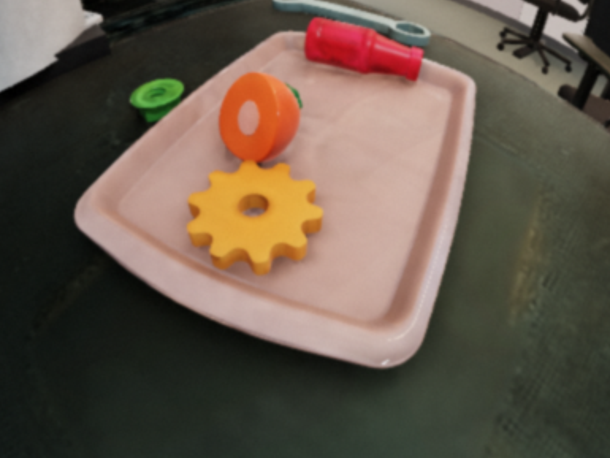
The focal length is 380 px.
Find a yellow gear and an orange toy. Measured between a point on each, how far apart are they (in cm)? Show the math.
Yellow gear: at (282, 192), depth: about 14.9 cm
Orange toy: at (259, 122), depth: about 15.3 cm
Offset in the image plane: about 3.2 cm
Depth offset = 15.3 - 14.9 = 0.4 cm
Total distance = sqrt(offset in the image plane^2 + depth offset^2) = sqrt(3.2^2 + 0.4^2) = 3.2 cm
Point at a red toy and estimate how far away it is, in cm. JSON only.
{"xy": [363, 59], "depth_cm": 22.0}
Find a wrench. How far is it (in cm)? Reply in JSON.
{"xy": [379, 21], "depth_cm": 29.3}
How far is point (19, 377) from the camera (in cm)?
10.5
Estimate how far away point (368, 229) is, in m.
0.15
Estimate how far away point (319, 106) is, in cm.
20.6
